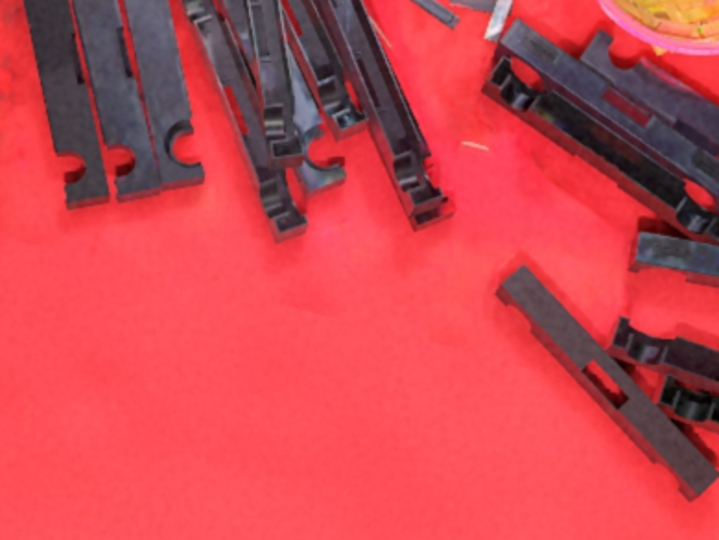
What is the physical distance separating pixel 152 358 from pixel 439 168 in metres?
0.236

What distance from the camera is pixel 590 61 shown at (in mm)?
2004

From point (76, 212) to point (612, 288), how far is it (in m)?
0.365

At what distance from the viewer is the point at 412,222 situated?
197.9 cm

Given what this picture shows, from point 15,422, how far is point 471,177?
0.350 meters

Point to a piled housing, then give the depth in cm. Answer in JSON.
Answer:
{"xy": [220, 65], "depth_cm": 199.5}

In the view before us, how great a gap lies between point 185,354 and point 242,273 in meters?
0.067

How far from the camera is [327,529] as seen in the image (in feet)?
6.345

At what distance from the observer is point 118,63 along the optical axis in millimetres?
1967

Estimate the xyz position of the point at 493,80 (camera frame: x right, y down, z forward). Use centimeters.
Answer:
(9.2, -13.0, 201.4)

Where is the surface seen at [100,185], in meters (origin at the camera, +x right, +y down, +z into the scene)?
(-0.171, -0.056, 1.947)

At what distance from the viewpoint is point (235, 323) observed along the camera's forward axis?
195.8 centimetres

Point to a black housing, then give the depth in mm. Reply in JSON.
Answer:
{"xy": [107, 34], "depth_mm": 1971}

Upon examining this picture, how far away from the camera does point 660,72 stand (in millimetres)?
2008

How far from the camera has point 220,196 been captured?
6.486ft

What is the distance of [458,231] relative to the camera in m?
1.990
